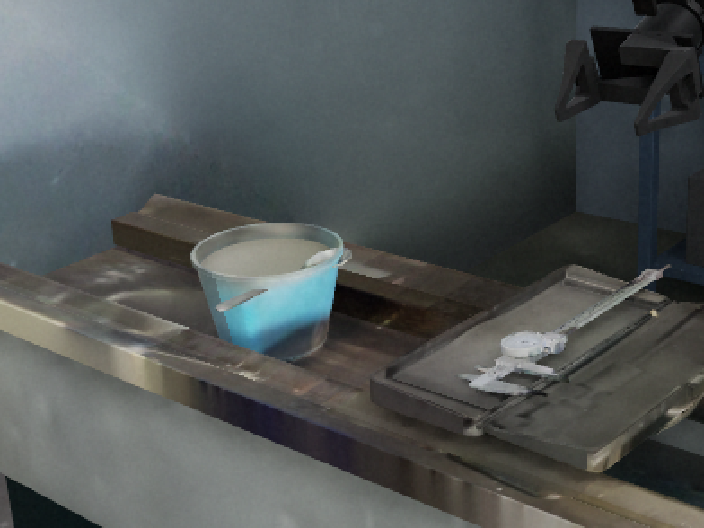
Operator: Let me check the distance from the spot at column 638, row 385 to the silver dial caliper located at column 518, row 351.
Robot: About 10.4 cm
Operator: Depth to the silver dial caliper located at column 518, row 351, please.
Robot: About 107.2 cm
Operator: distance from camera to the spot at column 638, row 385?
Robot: About 104.3 cm
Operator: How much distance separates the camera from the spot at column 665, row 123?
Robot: About 107.5 cm
